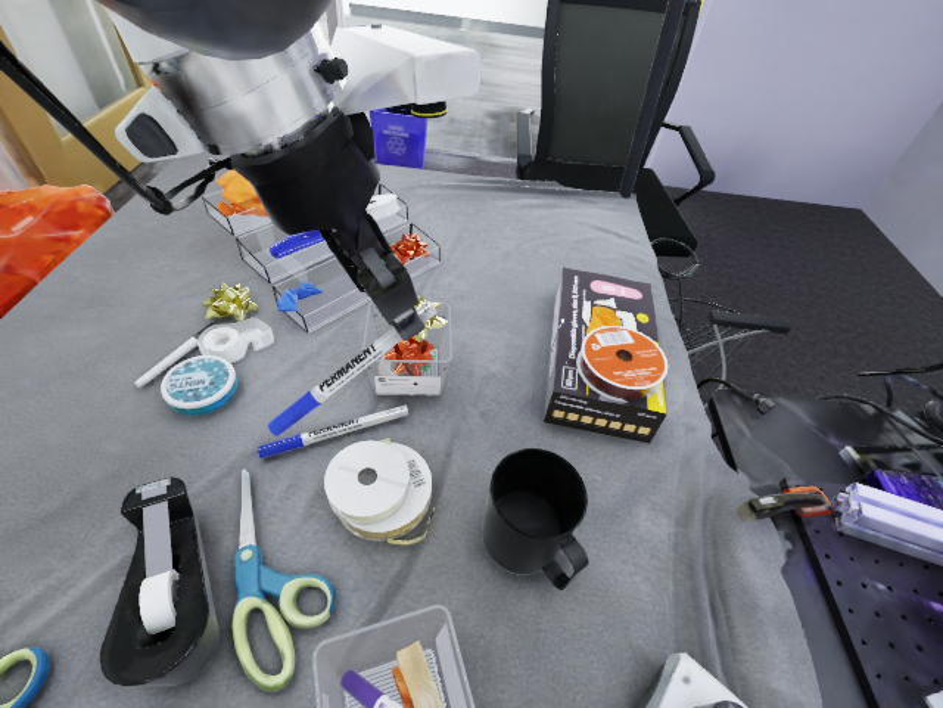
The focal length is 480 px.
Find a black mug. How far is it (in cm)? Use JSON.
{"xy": [538, 512], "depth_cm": 47.2}
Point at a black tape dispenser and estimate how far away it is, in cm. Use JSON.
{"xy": [151, 634], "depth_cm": 37.5}
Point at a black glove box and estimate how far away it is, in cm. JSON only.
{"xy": [643, 416], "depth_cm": 55.1}
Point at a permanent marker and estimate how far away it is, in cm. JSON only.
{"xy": [363, 359], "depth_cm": 39.0}
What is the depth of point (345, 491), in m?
0.460
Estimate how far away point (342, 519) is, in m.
0.482
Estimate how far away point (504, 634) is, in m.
0.427
